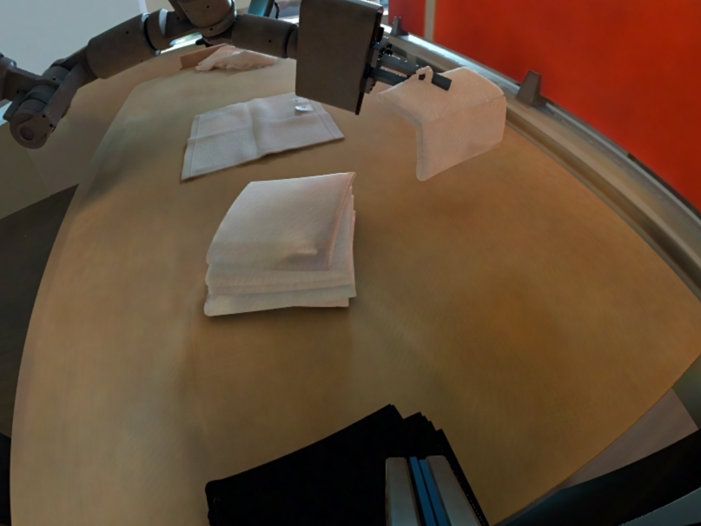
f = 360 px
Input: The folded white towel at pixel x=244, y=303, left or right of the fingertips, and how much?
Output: The off-center distance of the folded white towel at pixel x=244, y=303 from the gripper centerline is 14.3cm left.
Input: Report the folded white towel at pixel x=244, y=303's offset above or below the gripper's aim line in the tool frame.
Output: In the wrist view, the vertical jog that puts the tool tip in line with the folded white towel at pixel x=244, y=303 is 4.6cm up.
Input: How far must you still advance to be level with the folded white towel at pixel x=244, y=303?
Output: In the gripper's forward direction, the gap from the tips to the folded white towel at pixel x=244, y=303 measures 25.5cm.
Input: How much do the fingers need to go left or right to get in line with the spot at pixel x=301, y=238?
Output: The horizontal offset in the image from the tool tip to the spot at pixel x=301, y=238 is 8.0cm left.
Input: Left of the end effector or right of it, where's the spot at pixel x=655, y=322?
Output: The side of the gripper that the spot at pixel x=655, y=322 is on is the right.
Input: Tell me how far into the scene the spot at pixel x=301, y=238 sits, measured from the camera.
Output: Along the camera's viewing axis, the spot at pixel x=301, y=238 is 34.3cm out.
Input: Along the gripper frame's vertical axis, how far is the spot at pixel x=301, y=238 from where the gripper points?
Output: From the hand camera's perspective, the spot at pixel x=301, y=238 is offset from the gripper centerline by 11.1cm up.
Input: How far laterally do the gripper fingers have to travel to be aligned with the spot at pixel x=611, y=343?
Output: The horizontal offset in the image from the tool tip to the spot at pixel x=611, y=343 is 26.1cm right.
